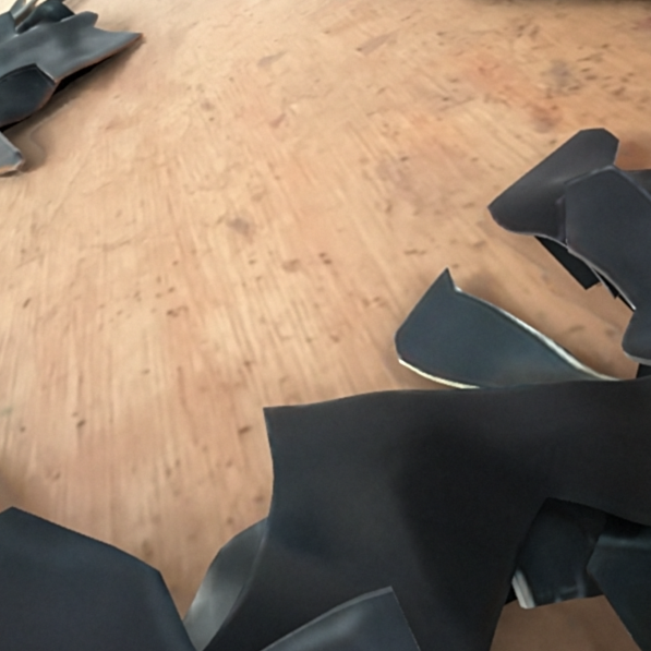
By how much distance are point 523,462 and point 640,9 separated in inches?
6.93

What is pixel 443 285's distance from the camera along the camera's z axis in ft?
0.532

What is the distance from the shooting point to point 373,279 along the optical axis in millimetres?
181

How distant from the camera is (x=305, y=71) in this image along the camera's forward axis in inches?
10.77

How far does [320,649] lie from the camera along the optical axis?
0.201ft

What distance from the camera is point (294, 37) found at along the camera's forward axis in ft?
0.979

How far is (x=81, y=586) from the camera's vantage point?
0.211ft

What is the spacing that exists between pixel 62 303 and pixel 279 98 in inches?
4.40

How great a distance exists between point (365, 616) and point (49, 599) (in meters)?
0.028

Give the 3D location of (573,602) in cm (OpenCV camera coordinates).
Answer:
(4.0, 4.5, 11.3)

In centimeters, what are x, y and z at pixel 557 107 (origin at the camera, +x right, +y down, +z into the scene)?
(6.6, -6.2, 19.8)

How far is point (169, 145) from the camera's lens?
277mm

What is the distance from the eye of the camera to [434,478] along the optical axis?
100mm

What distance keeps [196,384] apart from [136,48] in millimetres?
254

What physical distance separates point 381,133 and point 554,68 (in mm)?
56

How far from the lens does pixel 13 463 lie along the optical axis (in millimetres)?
189

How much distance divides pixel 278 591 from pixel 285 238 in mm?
131

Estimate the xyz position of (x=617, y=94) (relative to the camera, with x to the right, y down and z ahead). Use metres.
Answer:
(0.081, -0.064, 0.191)

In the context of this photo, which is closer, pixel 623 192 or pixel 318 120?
pixel 623 192
